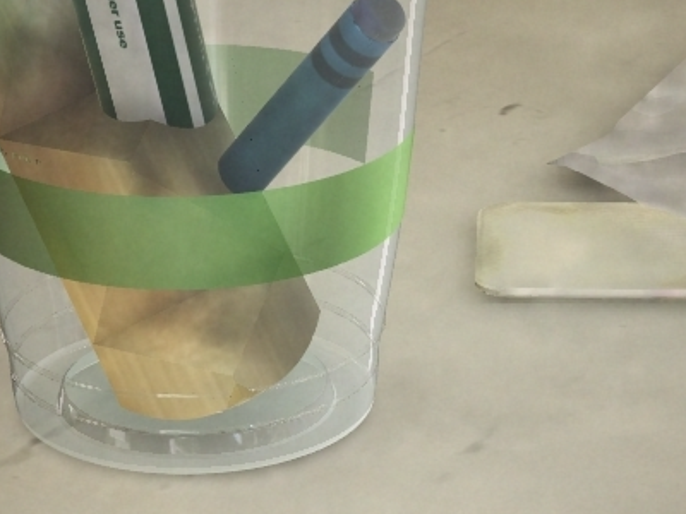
- the pale rounded slab near (609, 244) camera range: 53 cm.
- measured depth of the point at (517, 391): 48 cm.
- the point at (628, 300) camera distance: 51 cm.
- the point at (458, 95) depth estimate: 61 cm.
- direct distance the point at (517, 391)–the pale rounded slab near (609, 244): 6 cm.
- farther one between the point at (631, 269) and the point at (530, 23): The point at (530, 23).
- camera range to the point at (568, 143): 58 cm.
- depth at the point at (674, 139): 57 cm.
